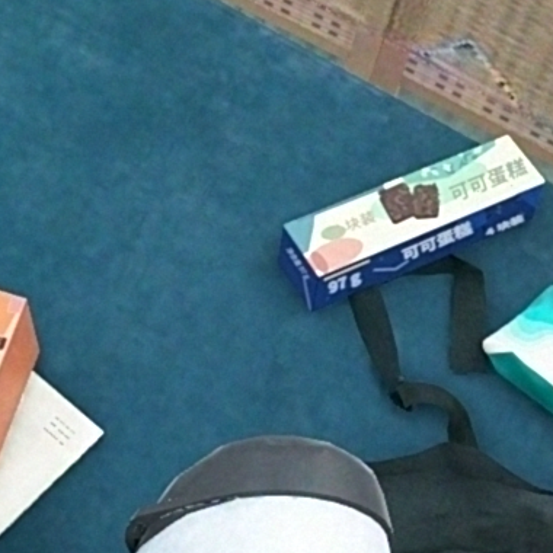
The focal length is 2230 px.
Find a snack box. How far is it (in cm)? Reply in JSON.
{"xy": [379, 245], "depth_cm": 172.4}
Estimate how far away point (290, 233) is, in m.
1.721
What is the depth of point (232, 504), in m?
0.989
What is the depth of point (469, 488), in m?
1.683
